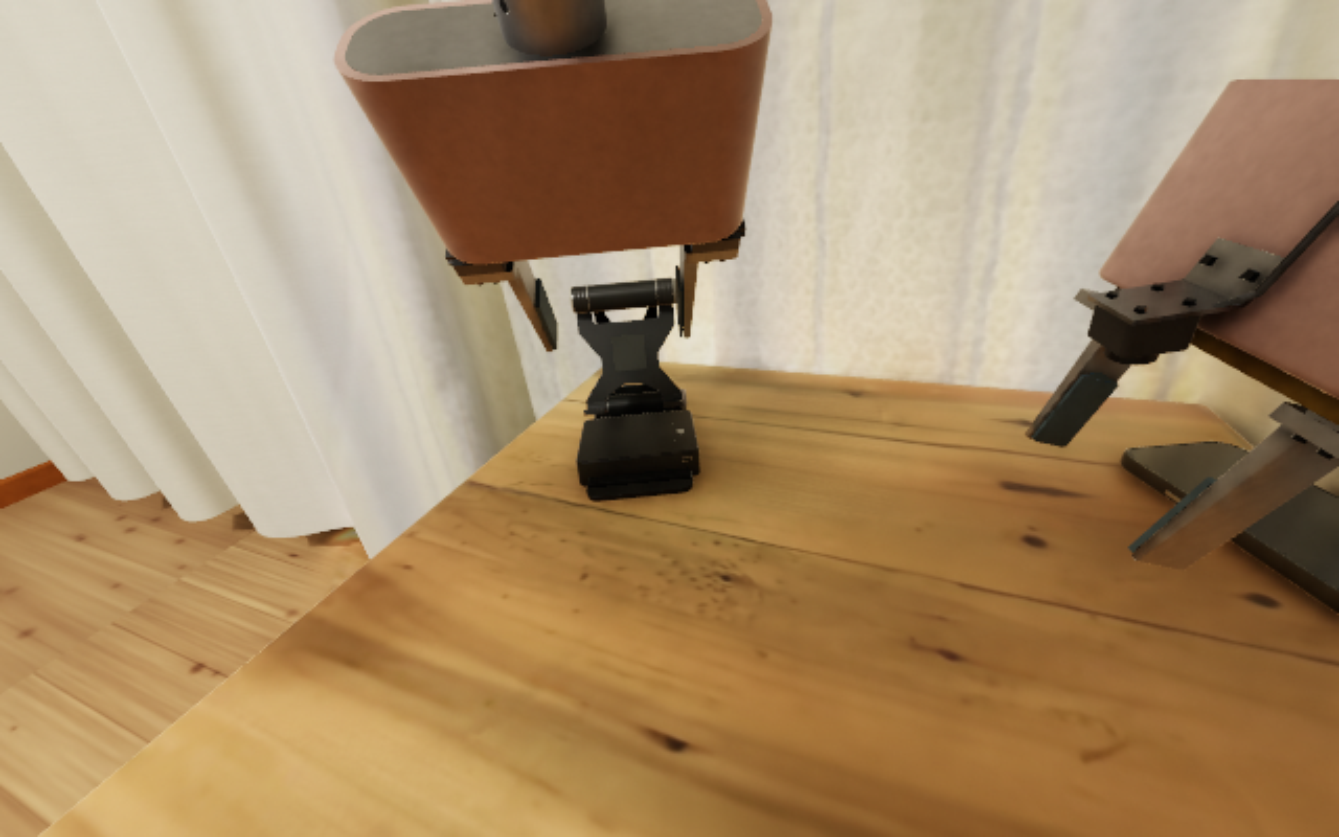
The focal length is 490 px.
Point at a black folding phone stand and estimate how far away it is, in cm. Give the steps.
Position in the image: (614, 450)
Opposite edges: (620, 282), (641, 497)
Apparent size = √((641 − 620)² + (497 − 282)²) = 216 px
True size ≈ 16.9 cm
Depth = focal length × true size / apparent size = 490 × 16.9 / 216 = 38.3 cm
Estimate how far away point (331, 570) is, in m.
1.12
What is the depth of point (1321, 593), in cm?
24.1
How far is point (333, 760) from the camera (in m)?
0.22
